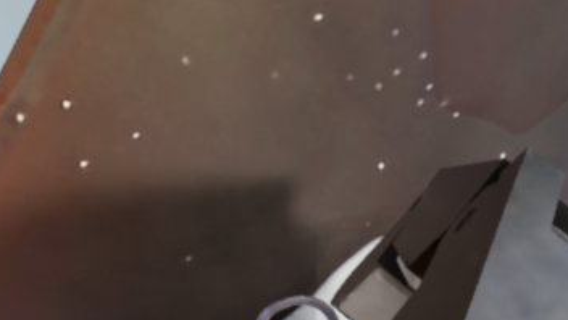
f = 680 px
**Question:** In three-dimensional space, how far apart are the surface at x=533, y=188 and the surface at x=334, y=301 (cm)? Just the number.
**Answer:** 9.7

**Question:** Between the surface at x=334, y=301 and the surface at x=480, y=218, what's closest to the camera?
**Answer:** surface at x=480, y=218

**Question:** What's the camera depth reading for the surface at x=415, y=257 (cm)? Just the number.
**Answer:** 11.8

**Question:** what depth is the surface at x=533, y=188 at
[cm] Just the number.
**Answer:** 9.5

**Question:** Say the depth of the surface at x=494, y=214. [cm] Just the number.
**Answer:** 9.1

**Question:** At what distance from the camera does the surface at x=463, y=262 appear (cm)? Just the number.
**Answer:** 8.7

